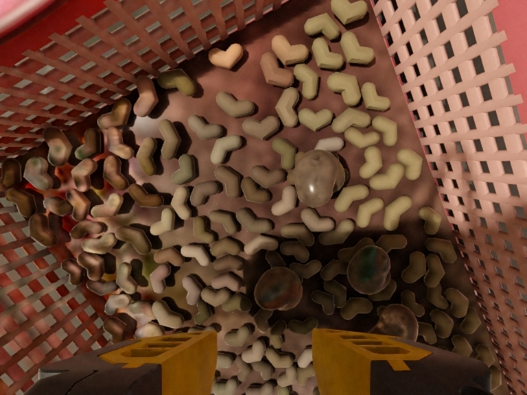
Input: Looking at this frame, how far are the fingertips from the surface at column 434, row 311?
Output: Looks like 11.2 cm.
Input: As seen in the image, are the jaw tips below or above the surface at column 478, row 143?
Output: In the image, the jaw tips are below the surface at column 478, row 143.
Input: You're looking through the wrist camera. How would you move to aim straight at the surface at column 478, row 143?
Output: 12.6 cm to the right and 9.6 cm up, roughly.
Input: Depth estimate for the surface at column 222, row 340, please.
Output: About 17.3 cm.
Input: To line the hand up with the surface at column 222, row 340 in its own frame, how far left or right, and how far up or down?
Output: The sideways and vertical offset from the gripper's axis to the surface at column 222, row 340 is 2.7 cm to the left and 2.8 cm down.
